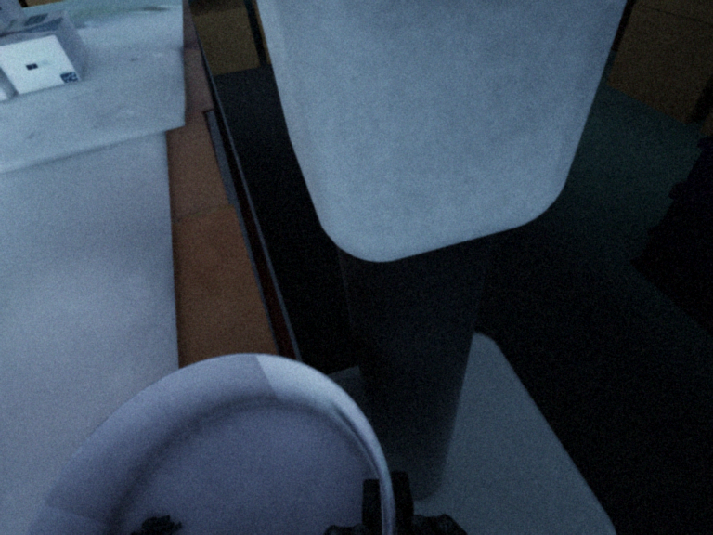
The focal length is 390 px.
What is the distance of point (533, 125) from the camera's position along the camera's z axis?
0.18m

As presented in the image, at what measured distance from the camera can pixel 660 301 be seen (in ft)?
4.13

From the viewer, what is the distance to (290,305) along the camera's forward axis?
1395mm

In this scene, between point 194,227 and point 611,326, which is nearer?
point 194,227

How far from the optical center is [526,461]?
0.73 m

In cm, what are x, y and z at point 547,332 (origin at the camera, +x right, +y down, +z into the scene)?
(59.4, 20.4, 121.6)

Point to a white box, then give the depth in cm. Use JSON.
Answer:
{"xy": [59, 56], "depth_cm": 85.3}

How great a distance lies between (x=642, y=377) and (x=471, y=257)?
44.35 inches

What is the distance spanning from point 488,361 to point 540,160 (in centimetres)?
75.7

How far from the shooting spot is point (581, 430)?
1007 millimetres

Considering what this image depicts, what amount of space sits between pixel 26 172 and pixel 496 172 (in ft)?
2.36

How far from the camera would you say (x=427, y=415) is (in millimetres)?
444

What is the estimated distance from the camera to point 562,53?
0.16 metres

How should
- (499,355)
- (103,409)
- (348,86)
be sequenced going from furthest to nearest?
(499,355) > (103,409) > (348,86)

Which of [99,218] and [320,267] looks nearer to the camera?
[99,218]

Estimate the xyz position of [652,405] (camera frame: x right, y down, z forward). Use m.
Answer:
(0.783, 0.365, 1.034)

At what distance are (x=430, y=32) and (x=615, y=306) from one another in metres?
1.40

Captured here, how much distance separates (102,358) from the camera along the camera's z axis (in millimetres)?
344
